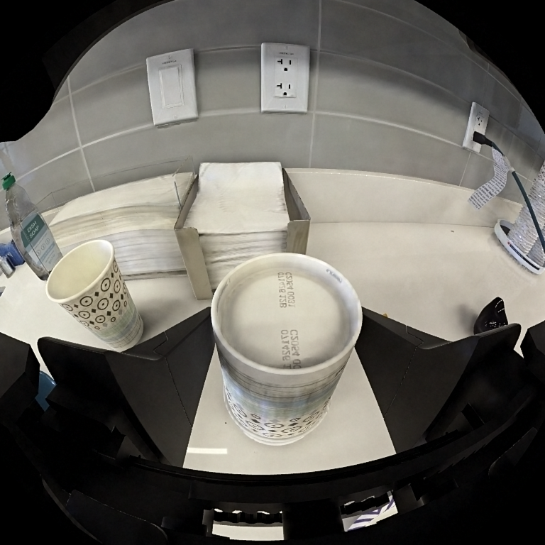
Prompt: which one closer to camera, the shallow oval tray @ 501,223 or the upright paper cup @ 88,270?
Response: upright paper cup

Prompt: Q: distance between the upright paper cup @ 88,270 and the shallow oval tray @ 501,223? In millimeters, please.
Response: 1016

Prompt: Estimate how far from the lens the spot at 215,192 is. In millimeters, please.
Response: 299

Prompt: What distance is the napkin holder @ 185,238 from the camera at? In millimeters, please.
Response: 219

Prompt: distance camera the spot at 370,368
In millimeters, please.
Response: 84

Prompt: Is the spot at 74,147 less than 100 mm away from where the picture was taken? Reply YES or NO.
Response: NO.

